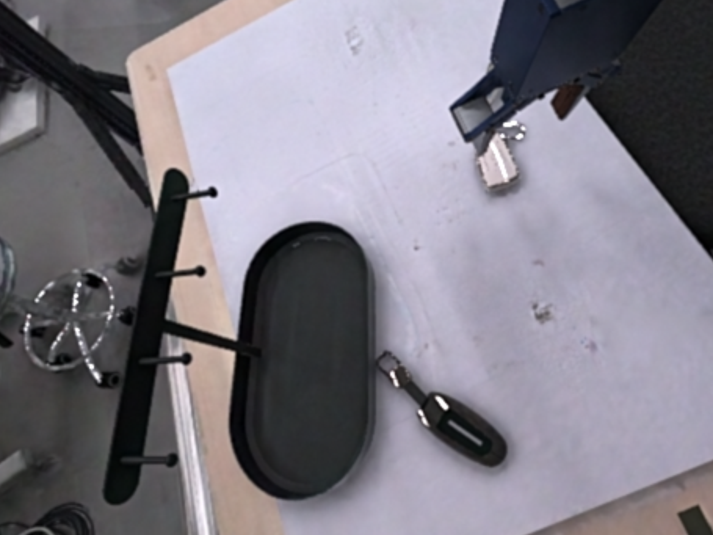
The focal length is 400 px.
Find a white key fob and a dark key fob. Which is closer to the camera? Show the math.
White key fob: at (506, 171), depth: about 45.5 cm
Dark key fob: at (491, 452), depth: about 37.2 cm
Comparison: 37.2 < 45.5
Closer: dark key fob
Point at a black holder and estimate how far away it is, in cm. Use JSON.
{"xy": [295, 454], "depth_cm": 42.5}
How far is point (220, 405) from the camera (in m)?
0.487
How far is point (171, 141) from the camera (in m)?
0.638
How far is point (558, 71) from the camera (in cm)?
25.9
